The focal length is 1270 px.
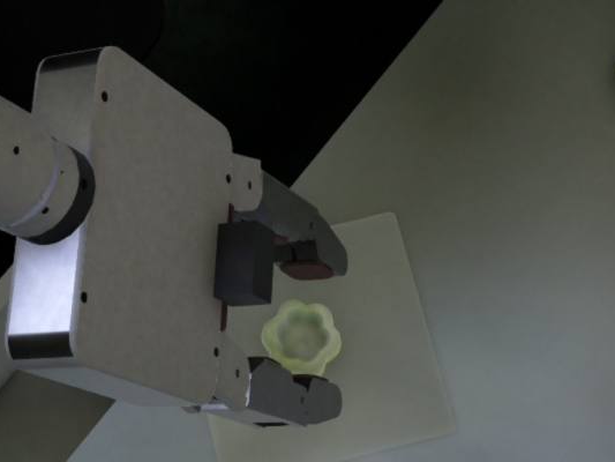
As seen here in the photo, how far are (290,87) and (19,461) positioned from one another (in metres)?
0.56

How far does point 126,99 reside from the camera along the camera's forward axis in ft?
1.99

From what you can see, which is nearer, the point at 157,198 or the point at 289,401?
the point at 157,198

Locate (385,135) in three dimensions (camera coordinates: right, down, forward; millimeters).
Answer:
(57, -69, 923)

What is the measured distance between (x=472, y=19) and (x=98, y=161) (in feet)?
1.46

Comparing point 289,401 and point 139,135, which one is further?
point 289,401

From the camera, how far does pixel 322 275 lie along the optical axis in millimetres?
822

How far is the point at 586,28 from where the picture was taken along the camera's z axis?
94.5 cm

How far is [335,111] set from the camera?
1398 mm

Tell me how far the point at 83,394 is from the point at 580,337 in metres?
0.40

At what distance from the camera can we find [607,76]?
934 millimetres

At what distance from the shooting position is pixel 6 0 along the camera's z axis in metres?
1.16

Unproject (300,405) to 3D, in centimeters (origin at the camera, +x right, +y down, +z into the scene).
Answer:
(-0.4, 10.3, 75.4)

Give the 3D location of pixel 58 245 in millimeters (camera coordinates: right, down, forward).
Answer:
(-112, 6, 572)

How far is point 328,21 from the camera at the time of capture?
1.43 metres

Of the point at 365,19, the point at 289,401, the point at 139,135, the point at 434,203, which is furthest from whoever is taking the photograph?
the point at 365,19

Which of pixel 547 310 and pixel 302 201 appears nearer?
pixel 302 201

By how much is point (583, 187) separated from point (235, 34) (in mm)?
616

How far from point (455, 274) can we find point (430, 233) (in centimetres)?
3.4

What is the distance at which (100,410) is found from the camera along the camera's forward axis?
1.03 meters

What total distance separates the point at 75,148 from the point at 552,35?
473 millimetres

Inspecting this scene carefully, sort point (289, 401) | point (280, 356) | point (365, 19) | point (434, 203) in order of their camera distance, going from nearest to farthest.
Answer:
point (289, 401)
point (280, 356)
point (434, 203)
point (365, 19)

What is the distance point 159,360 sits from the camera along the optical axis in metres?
0.61
